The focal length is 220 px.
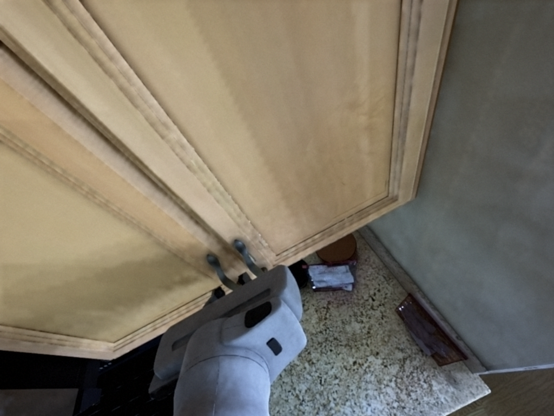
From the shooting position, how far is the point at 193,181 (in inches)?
9.74

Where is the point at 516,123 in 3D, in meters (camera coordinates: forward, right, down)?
(0.244, 0.262, -0.093)

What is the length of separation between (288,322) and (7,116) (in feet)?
0.931

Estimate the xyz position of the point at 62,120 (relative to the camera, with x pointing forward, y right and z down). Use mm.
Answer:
(175, -169, -69)

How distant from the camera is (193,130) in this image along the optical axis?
0.724 ft

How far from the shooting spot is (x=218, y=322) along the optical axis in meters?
0.237

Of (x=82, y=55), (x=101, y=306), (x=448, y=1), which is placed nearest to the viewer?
(x=82, y=55)

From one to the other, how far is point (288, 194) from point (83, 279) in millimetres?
302

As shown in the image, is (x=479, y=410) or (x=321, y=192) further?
(x=479, y=410)

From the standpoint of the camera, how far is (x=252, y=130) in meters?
0.242

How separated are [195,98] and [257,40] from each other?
7.4 cm

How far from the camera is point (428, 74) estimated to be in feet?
0.856

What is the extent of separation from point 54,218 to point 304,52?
30.1cm

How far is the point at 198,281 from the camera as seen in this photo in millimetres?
394

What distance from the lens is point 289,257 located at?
16.99 inches

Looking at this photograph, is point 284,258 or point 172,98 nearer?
point 172,98

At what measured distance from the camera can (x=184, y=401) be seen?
6.98 inches
